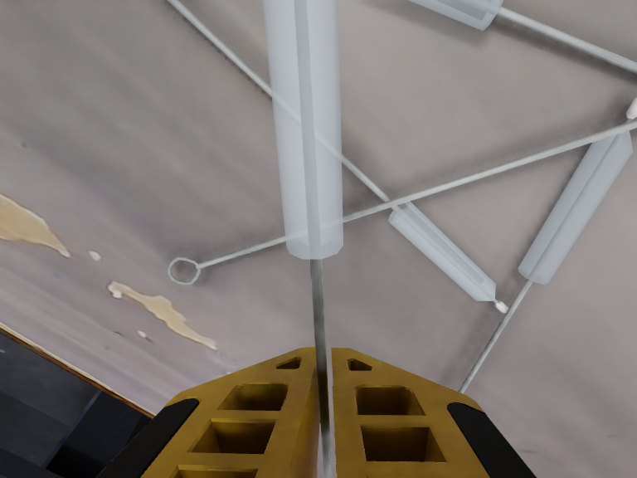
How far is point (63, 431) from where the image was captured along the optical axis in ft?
4.829

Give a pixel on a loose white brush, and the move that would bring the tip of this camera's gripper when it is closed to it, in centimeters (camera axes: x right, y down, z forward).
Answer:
(311,87), offset (-0.3, -5.3, -4.6)

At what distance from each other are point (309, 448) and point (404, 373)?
0.94 inches

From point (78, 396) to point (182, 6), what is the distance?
65.98 inches

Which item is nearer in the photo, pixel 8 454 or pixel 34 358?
pixel 8 454

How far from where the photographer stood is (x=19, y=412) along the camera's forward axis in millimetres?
1432

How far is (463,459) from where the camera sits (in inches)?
1.85

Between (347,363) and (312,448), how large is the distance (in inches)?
0.73

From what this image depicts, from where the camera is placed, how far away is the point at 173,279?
14.0 cm

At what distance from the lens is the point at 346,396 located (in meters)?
0.064

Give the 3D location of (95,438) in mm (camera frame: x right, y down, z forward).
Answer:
(-183, 164, 284)

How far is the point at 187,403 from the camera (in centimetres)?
6.2

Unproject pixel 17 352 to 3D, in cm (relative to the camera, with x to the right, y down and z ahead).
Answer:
(-108.4, 40.8, 124.5)

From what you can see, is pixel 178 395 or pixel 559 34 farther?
pixel 559 34

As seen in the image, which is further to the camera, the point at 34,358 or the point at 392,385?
the point at 34,358

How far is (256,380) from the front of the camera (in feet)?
0.232

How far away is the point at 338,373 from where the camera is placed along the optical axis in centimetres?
7.3

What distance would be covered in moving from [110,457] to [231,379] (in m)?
0.301
